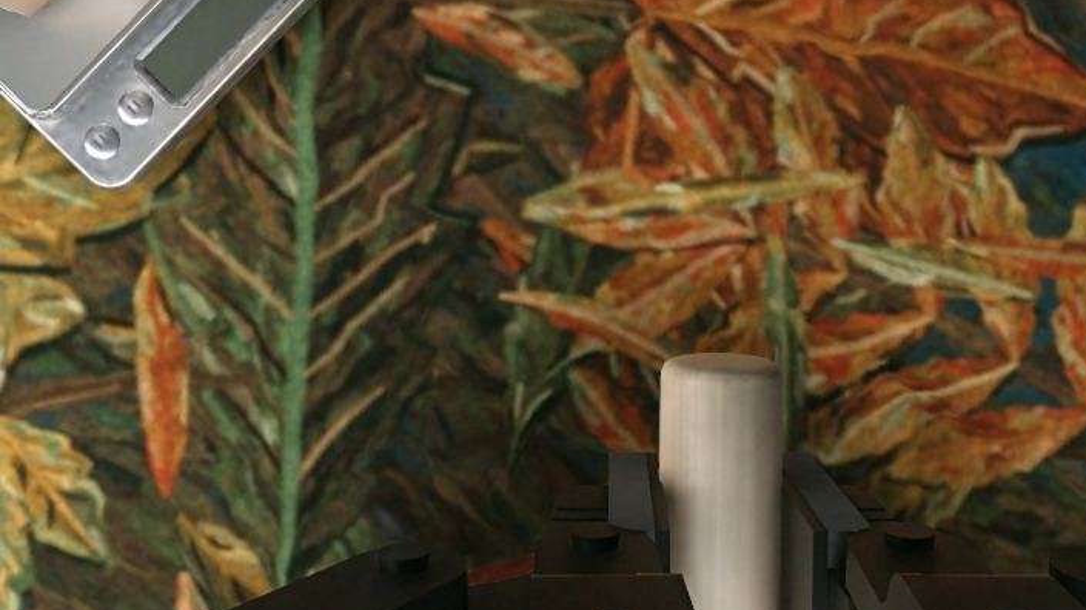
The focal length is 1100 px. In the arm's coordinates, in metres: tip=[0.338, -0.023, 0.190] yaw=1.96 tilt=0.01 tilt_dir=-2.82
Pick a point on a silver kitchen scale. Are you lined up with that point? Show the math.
Silver kitchen scale: pixel (207, 16)
Spot straight below the gripper: (648, 355)
Gap right in the picture: about -0.117 m
Gap up in the picture: about 0.091 m
Picture right, in the arm's axes = (cos(yaw), sin(yaw)) = (cos(1.96), sin(1.96)) = (-0.379, 0.925)
Picture up, in the arm's axes = (-sin(yaw), cos(yaw)) = (-0.925, -0.379)
Move = gap right * picture right + gap up * picture up = -0.117 * (-0.379, 0.925) + 0.091 * (-0.925, -0.379) = (-0.040, -0.143) m
Target = tip + move = (0.338, -0.023) + (-0.040, -0.143) = (0.298, -0.166) m
Length of the move = sqrt((-0.040)^2 + (-0.143)^2) = 0.148 m
Lined up (within 0.02 m)? 0.148 >= 0.02, so no
